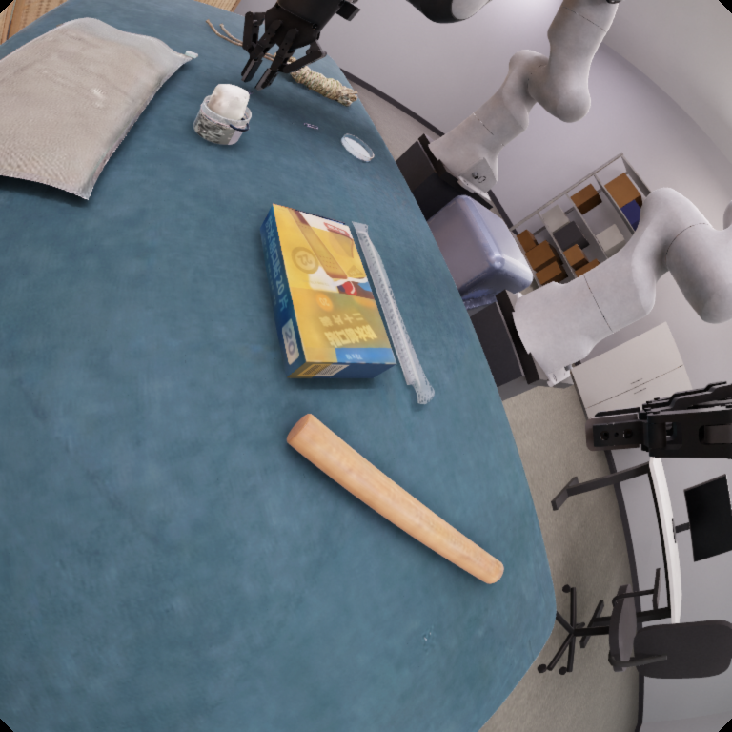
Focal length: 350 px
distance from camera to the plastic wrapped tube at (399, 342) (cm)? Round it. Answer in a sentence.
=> The plastic wrapped tube at (399, 342) has a depth from the camera of 33 centimeters.
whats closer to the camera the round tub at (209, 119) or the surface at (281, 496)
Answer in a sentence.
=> Of the surface at (281, 496) and the round tub at (209, 119), the one nearer the lens is the surface at (281, 496).
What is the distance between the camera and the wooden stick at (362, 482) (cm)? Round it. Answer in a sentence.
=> From where the picture was taken, the wooden stick at (362, 482) is about 23 centimeters away.
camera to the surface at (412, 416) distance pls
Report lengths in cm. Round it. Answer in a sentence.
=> The depth of the surface at (412, 416) is 32 centimeters.
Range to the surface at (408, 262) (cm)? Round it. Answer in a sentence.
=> Looking through the camera, the surface at (408, 262) is about 43 centimeters away.
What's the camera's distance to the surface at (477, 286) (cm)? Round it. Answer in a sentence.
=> The surface at (477, 286) sits 68 centimeters from the camera.
